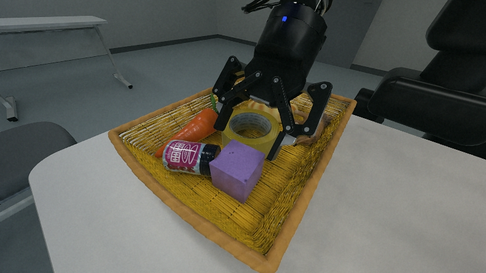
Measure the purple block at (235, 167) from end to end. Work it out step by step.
Actual size: about 7.9 cm
Edge pixels: (222, 190), (249, 146)
Size in pixels = sqrt((249 - 222)^2 + (190 - 146)^2) = 52 px
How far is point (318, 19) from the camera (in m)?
0.156
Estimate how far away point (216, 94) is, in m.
0.221
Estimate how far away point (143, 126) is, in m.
0.275
